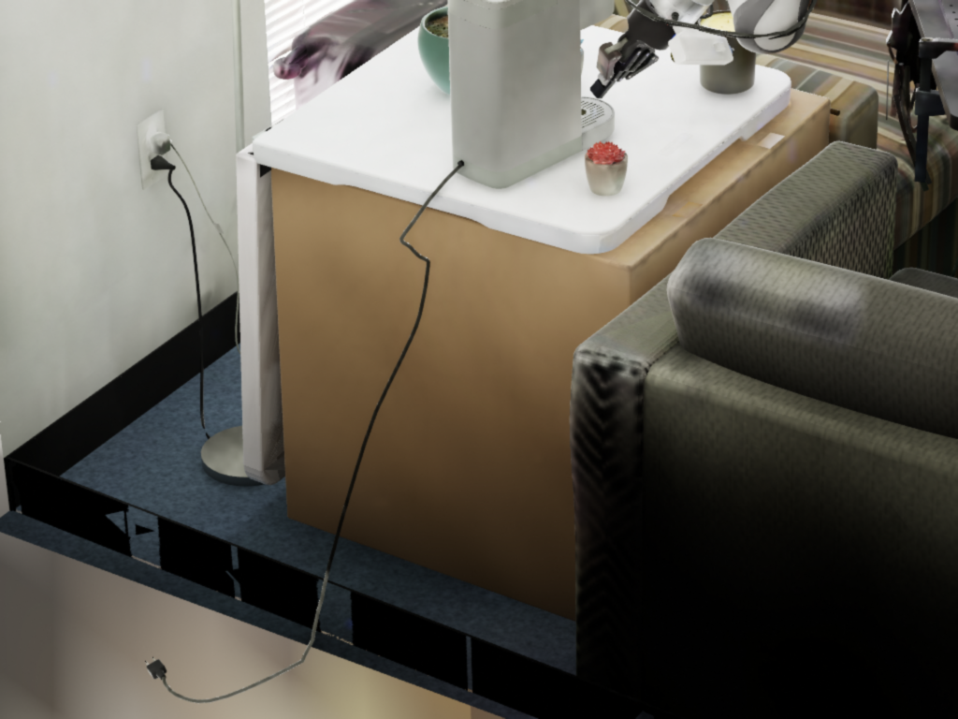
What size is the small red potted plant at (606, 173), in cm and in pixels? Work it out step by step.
Real size ≈ 7.7 cm
Opposite edges: (606, 141), (606, 196)
Apparent size = 196 − 141 = 55 px
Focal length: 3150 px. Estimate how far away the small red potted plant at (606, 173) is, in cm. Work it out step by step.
Depth = focal length × real size ÷ apparent size = 3150 × 7.7 ÷ 55 = 441.0 cm
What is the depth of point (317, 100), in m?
4.768
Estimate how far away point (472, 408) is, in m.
4.666
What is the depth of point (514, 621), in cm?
476.4
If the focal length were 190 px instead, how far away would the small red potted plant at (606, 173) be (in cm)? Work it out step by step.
Depth = focal length × real size ÷ apparent size = 190 × 7.7 ÷ 55 = 26.6 cm
